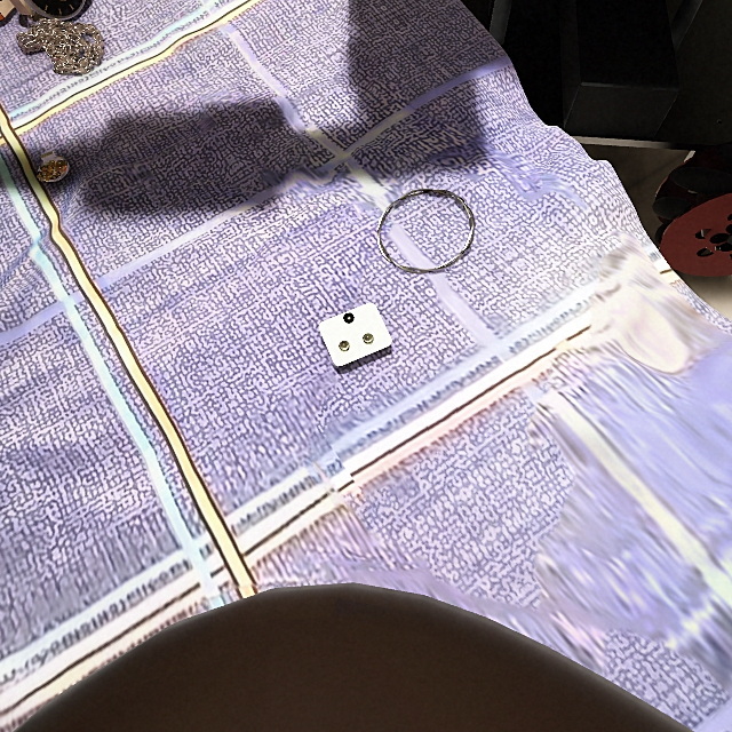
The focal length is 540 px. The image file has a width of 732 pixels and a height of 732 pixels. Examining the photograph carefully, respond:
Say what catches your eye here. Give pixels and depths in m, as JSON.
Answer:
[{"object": "thin bangle", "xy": [466, 247], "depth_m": 0.281}, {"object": "earring card", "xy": [372, 332], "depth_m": 0.262}]

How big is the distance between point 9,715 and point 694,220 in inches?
29.71

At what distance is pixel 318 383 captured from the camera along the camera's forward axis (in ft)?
0.85

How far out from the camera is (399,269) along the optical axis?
282mm

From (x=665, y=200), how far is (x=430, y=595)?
65.2cm

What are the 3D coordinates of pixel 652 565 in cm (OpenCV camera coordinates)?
(11.6, 8.1, 22.0)

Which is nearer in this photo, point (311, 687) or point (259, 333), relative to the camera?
point (311, 687)

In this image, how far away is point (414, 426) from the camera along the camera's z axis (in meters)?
0.25

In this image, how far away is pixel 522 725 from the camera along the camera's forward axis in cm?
8.5

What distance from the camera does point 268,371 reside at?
26.3 cm

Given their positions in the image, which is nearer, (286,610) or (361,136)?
(286,610)

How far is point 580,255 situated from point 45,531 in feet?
0.93

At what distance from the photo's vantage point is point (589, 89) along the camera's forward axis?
0.62 metres

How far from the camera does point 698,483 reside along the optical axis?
0.23m

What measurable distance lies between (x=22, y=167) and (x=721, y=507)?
0.42 m

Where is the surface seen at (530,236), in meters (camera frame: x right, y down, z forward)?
(0.086, -0.068, 0.285)

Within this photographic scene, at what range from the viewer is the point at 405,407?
0.25m

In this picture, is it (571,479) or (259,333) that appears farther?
(259,333)
